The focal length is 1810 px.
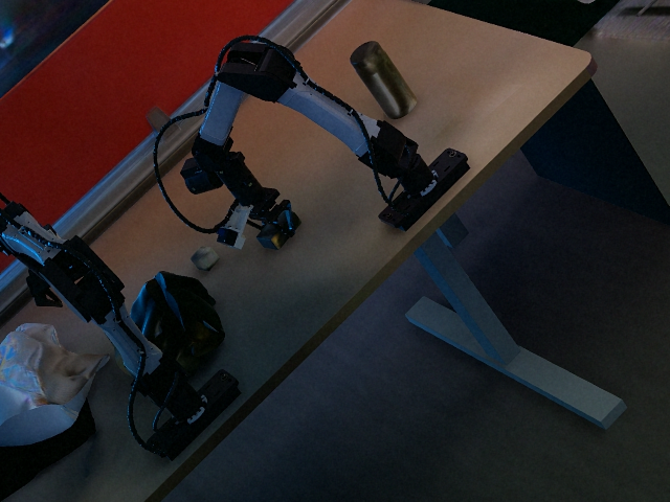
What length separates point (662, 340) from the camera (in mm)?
3999

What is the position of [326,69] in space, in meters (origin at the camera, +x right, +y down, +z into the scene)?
(-0.020, -0.412, 4.119)

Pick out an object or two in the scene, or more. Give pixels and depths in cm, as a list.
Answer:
- small grey-green block (201, 256): 374.3 cm
- metallic flask (385, 76): 372.2 cm
- black cloth (29, 457): 360.9 cm

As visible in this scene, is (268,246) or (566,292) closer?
(268,246)

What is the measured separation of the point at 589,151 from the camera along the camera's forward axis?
14.116 ft

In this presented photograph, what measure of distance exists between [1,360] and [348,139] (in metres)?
0.858

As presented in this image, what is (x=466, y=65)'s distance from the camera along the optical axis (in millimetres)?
3788

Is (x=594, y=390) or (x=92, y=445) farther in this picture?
(x=594, y=390)

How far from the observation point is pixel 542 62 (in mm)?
3632

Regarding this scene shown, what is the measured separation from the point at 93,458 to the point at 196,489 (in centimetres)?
108.3

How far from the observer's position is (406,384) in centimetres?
438.6

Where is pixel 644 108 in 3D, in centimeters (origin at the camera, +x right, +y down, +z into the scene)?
(69.4, -32.0, 406.8)

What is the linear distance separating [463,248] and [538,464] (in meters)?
0.882

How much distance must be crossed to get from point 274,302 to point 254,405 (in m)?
0.258

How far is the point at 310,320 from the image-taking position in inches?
134.70

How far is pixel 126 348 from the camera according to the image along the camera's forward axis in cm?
321.4

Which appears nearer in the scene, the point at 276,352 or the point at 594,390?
the point at 276,352

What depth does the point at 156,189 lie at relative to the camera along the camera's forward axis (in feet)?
13.611
